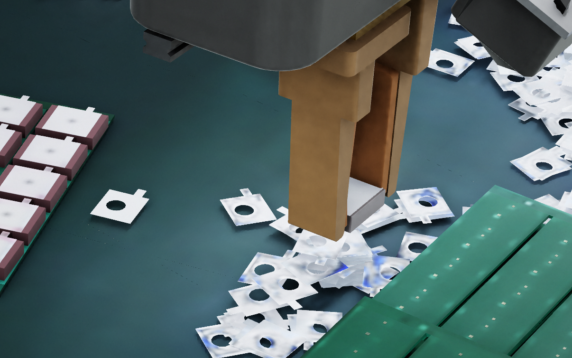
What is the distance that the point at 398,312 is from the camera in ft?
2.19

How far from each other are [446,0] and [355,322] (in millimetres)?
300

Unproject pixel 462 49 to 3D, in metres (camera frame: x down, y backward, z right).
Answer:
(-0.048, -0.909, 0.065)

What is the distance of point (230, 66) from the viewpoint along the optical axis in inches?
34.96

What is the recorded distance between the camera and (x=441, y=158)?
2.765 feet

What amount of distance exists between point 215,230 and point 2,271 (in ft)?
0.25

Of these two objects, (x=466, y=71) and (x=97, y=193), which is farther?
(x=466, y=71)

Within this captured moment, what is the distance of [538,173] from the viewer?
834 millimetres

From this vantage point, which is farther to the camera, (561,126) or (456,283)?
(561,126)

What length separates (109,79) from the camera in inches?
34.48

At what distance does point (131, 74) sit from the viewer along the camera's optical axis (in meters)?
0.88

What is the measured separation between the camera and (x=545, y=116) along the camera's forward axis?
0.86 meters

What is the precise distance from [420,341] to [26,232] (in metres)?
0.16

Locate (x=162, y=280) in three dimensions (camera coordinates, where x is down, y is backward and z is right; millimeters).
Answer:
(32, -771, -39)

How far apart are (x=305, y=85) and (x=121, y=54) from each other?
330 mm

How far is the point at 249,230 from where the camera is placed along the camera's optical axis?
31.43 inches

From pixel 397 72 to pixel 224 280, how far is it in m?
0.20

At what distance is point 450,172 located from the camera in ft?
2.74

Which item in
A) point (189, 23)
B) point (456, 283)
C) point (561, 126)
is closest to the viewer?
point (189, 23)

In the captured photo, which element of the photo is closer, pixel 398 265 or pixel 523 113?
pixel 398 265

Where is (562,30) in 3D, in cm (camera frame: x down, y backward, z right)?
(-3.2, -53.0, 5.9)

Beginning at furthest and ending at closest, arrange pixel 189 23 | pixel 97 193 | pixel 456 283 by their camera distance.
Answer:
pixel 97 193 > pixel 456 283 > pixel 189 23

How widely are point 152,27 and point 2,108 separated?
332 millimetres
